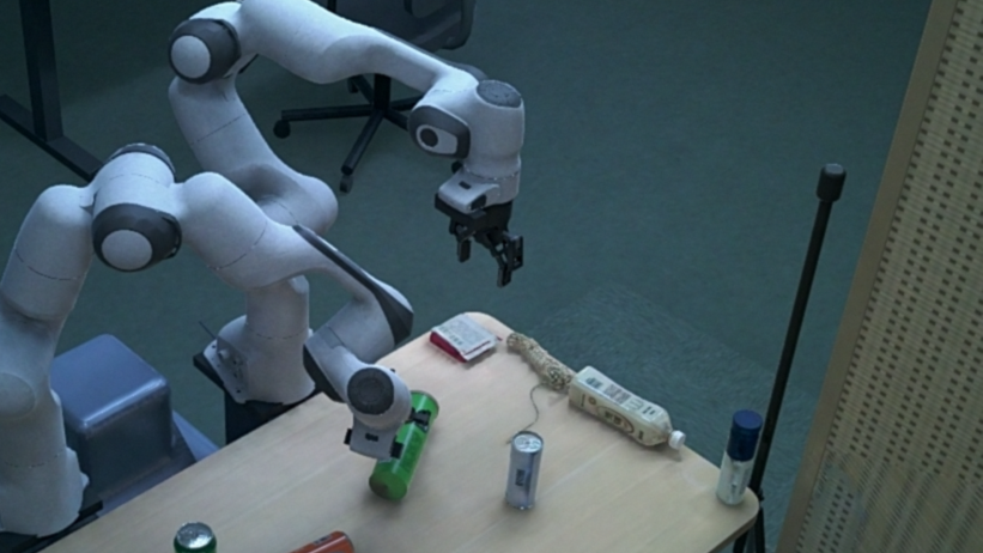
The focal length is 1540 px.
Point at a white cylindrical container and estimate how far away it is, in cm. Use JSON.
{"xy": [736, 451], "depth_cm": 251.4}
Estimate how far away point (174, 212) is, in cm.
210.0
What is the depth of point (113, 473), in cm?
274.6
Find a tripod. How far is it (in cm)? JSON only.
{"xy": [833, 180], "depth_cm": 227.6}
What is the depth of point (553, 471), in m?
2.64
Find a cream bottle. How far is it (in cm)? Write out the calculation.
Position in the image: (590, 399)
Edges: (572, 379), (671, 437)
Apparent size = sqrt((671 - 572)^2 + (437 - 379)^2) = 115 px
Physical size ≈ 20.5 cm
Distance = focal length * physical size / apparent size = 1540 * 20.5 / 115 = 274.5 cm
